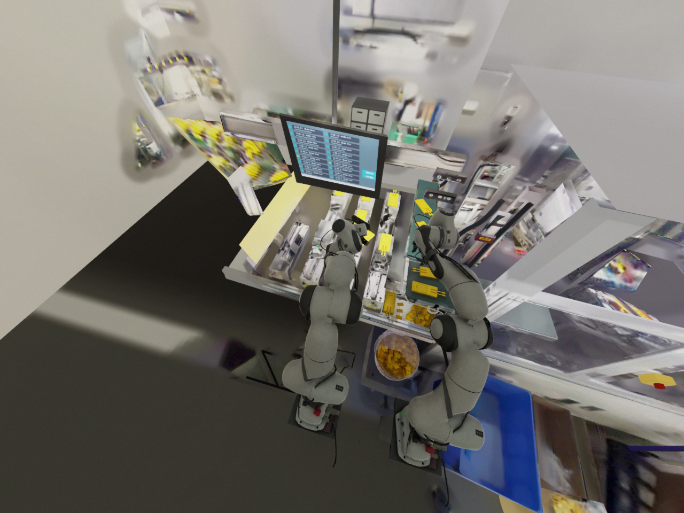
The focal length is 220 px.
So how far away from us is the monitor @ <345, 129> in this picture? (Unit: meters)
About 1.20 m.

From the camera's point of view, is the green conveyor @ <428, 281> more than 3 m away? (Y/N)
N.

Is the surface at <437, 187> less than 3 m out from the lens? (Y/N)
Y.

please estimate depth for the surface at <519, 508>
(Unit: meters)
About 1.22 m.

